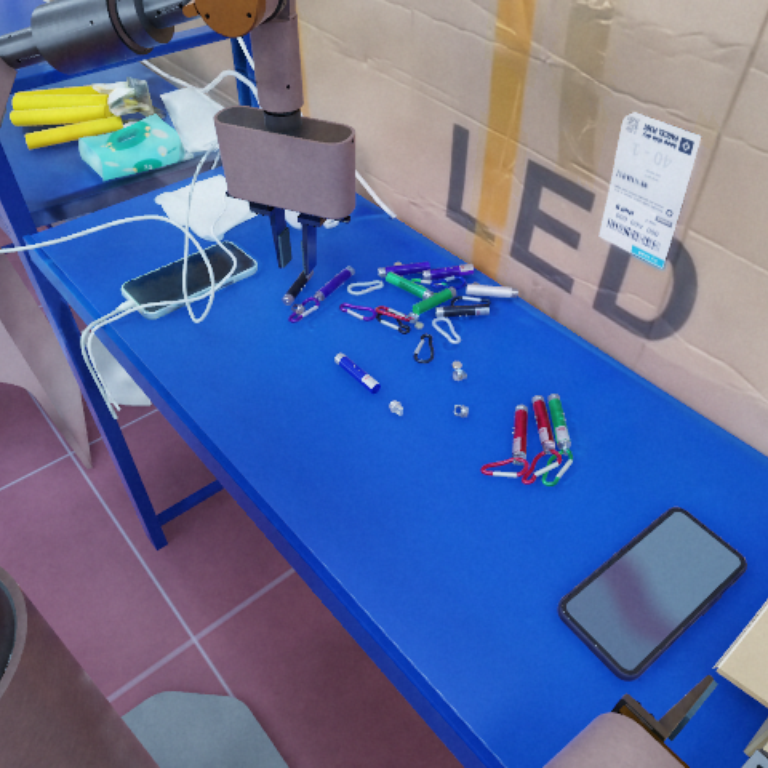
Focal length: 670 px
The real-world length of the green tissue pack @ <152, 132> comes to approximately 0.13 m.
